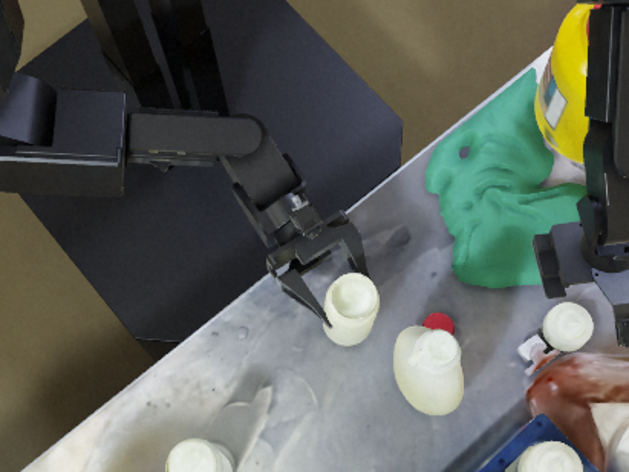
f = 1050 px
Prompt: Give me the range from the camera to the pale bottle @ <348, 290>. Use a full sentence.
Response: The camera's distance to the pale bottle @ <348, 290> comes out to 1.14 m.

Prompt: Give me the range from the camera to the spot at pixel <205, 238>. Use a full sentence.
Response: The camera's distance to the spot at pixel <205, 238> comes out to 1.82 m.

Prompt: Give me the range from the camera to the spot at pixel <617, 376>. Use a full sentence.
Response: The camera's distance to the spot at pixel <617, 376> comes out to 1.23 m.

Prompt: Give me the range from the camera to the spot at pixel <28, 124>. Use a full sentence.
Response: The camera's distance to the spot at pixel <28, 124> comes out to 1.13 m.

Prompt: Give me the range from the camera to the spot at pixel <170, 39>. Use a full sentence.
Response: The camera's distance to the spot at pixel <170, 39> comes out to 1.57 m.

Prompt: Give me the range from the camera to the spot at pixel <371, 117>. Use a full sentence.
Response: The camera's distance to the spot at pixel <371, 117> comes out to 1.88 m.

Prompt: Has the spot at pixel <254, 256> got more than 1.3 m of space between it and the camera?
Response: Yes

